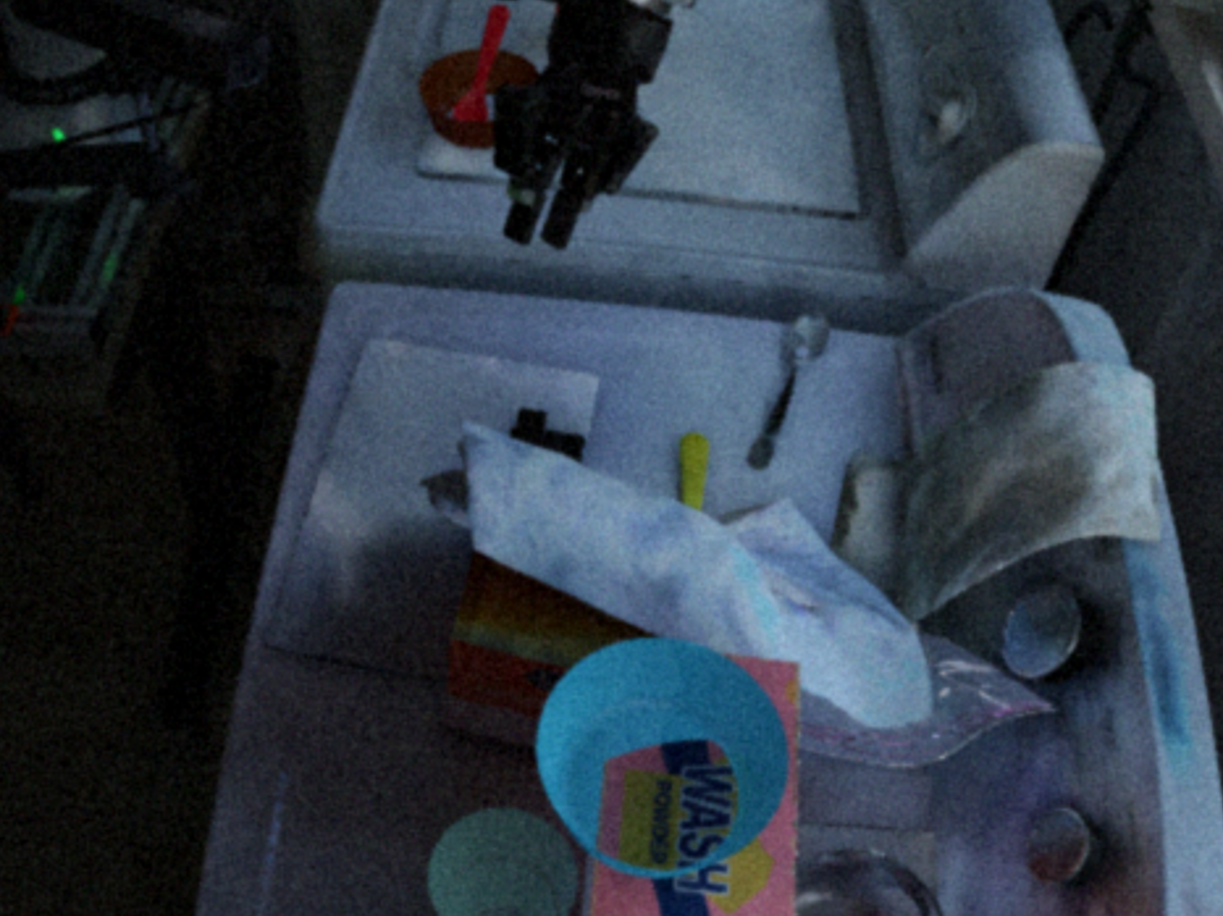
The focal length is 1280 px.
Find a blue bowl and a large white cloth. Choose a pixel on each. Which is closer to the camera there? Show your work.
Blue bowl: pixel (646, 688), depth ≈ 64.8 cm
Large white cloth: pixel (704, 565), depth ≈ 78.9 cm
Depths: 64.8 < 78.9
Answer: blue bowl
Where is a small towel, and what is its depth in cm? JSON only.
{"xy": [964, 520], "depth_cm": 90.8}
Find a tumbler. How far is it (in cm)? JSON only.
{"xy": [515, 854], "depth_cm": 74.8}
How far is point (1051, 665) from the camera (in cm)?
80.5
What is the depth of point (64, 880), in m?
1.669
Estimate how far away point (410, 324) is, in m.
1.057
